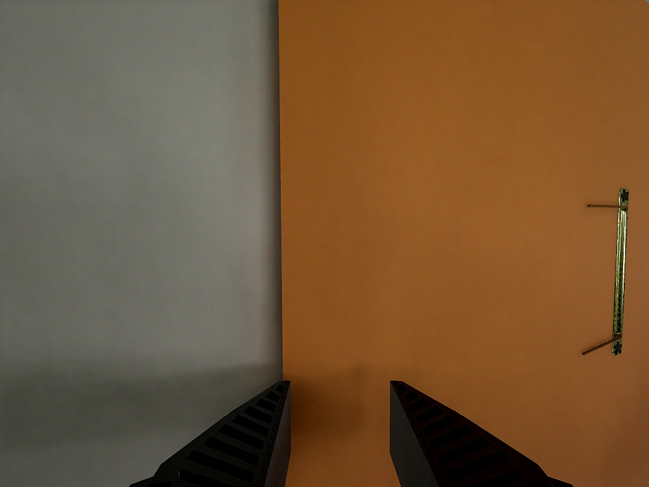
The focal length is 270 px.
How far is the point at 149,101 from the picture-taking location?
4.10 inches

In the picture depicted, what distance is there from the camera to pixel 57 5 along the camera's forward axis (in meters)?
0.10

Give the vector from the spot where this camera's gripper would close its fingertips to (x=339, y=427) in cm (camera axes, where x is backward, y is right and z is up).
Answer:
(-1.2, 0.0, -1.2)

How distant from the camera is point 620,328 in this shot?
0.17 meters

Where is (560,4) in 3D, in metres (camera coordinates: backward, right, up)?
(-0.148, 0.127, 0.129)

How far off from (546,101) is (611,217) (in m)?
0.09

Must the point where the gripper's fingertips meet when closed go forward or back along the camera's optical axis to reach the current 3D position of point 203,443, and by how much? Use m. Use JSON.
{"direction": "back", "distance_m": 0.031}

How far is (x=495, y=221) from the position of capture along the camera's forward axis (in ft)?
0.45

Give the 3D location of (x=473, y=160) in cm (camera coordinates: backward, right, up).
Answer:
(-13.2, 7.2, 4.0)

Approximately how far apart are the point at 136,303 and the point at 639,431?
31.1 cm

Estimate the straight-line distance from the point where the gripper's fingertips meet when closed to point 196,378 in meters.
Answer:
0.06

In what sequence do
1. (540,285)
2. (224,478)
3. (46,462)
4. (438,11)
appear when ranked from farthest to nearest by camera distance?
(540,285), (438,11), (46,462), (224,478)

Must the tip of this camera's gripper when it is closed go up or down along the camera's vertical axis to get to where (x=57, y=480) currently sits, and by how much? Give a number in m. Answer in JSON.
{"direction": "down", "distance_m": 0.023}

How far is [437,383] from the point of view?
12.9cm

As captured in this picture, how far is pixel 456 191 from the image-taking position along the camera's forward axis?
0.423 feet

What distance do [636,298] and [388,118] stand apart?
0.21m

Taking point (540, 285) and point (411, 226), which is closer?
point (411, 226)

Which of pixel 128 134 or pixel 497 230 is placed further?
pixel 497 230

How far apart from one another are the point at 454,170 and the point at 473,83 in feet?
0.14

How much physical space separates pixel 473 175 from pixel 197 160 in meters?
0.12

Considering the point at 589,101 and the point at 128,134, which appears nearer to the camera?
the point at 128,134

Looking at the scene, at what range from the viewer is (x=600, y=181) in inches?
6.41

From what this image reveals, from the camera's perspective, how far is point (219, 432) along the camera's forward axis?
7.4 cm

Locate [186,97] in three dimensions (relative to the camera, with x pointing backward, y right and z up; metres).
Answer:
(-0.108, -0.054, 0.057)

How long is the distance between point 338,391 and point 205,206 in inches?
3.67

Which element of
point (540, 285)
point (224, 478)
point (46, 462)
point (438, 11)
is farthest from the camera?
point (540, 285)

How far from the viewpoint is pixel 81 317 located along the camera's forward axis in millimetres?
101
